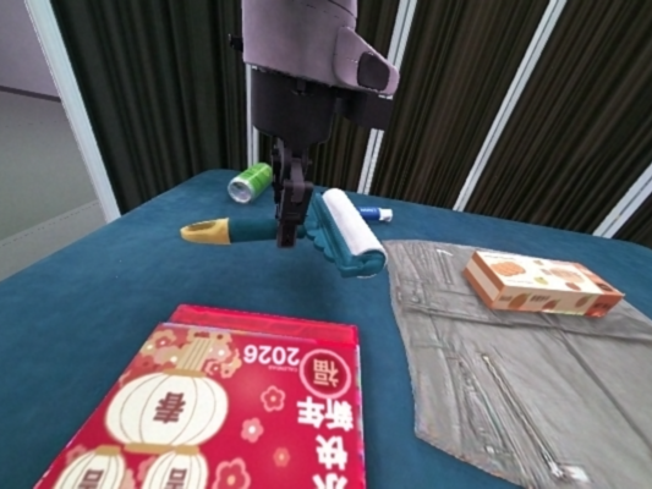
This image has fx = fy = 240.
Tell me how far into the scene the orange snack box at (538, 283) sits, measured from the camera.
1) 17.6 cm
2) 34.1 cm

2

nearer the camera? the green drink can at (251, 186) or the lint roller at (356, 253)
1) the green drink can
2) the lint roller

2

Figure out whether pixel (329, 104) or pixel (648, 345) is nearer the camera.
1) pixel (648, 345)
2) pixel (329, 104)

2

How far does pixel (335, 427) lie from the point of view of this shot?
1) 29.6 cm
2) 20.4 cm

2

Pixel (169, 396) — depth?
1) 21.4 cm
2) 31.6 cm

1

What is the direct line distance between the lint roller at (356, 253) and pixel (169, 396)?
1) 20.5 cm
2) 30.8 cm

1

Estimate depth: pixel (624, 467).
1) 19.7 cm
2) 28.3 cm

1

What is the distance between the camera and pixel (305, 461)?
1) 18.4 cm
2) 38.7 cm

1

